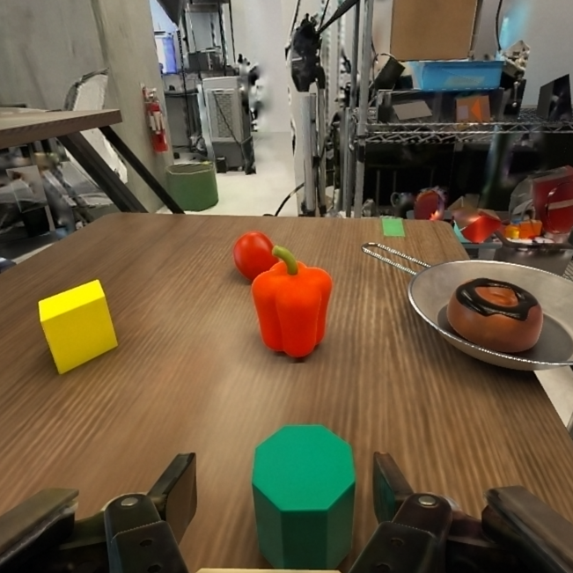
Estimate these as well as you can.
The straight-line distance between the green block at (320, 476) and the brown toy doughnut at (509, 306) is 185 millimetres.
The bell pepper at (283, 326) appears at a camera distance of 254 millimetres.
The depth of the yellow block at (67, 326) is 260 millimetres.
